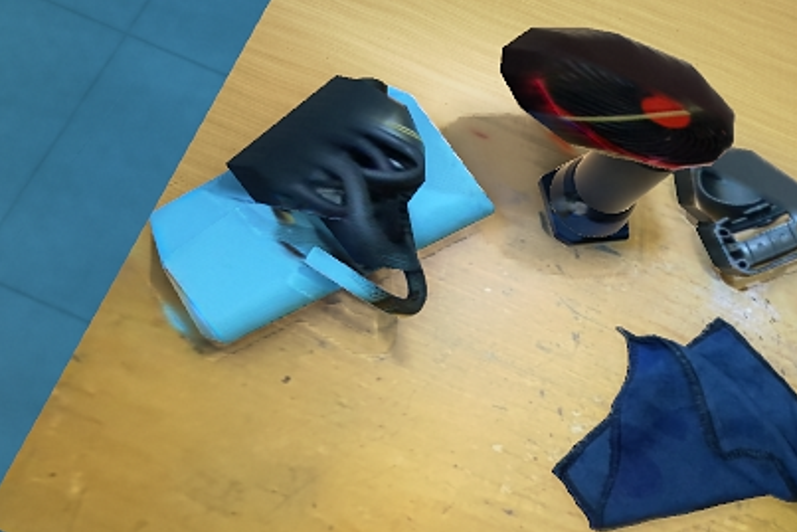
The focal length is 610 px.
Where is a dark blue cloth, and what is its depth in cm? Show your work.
Position in the image: (728, 404)
Opposite edges: (674, 340), (697, 511)
Size in pixels = √((697 − 674)² + (511 − 340)²) = 173 px
True size ≈ 9.0 cm
Depth = focal length × true size ÷ size in pixels = 610 × 9.0 ÷ 173 = 31.7 cm
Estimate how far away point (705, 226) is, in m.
0.363
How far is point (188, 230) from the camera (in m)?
0.328
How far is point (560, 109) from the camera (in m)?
0.275
